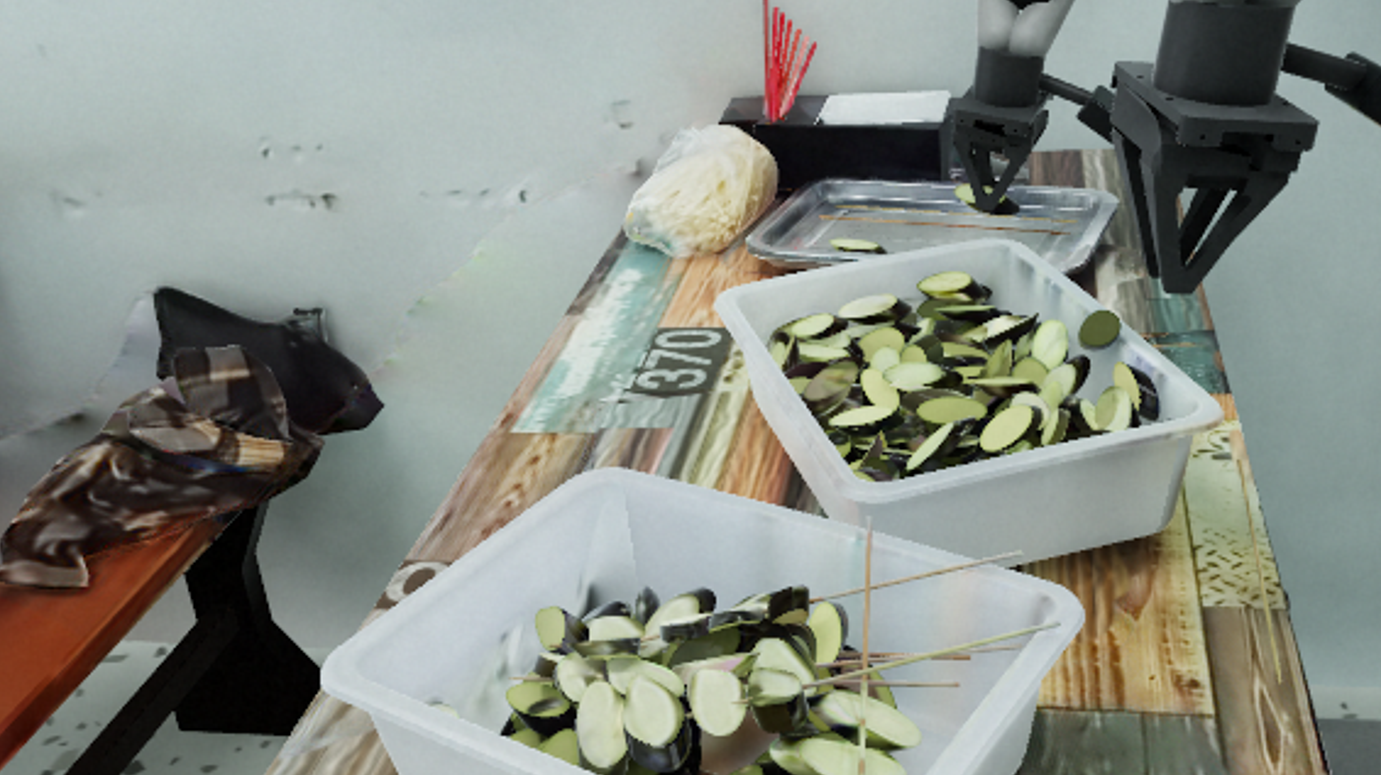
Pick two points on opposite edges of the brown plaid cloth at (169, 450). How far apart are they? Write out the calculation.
Real size ≈ 33.7 cm
Endpoints: (2, 534), (283, 394)
Size in pixels = sqrt((283 - 2)^2 + (534 - 394)^2) = 314 px
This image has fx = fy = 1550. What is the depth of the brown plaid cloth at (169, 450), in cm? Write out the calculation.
Depth = focal length * real size / size in pixels = 1550 * 33.7 / 314 = 166.4 cm
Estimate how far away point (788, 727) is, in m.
0.72
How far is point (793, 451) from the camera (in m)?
1.07
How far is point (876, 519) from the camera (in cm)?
90.7
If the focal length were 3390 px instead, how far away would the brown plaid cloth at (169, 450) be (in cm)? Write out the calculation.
Depth = focal length * real size / size in pixels = 3390 * 33.7 / 314 = 363.8 cm
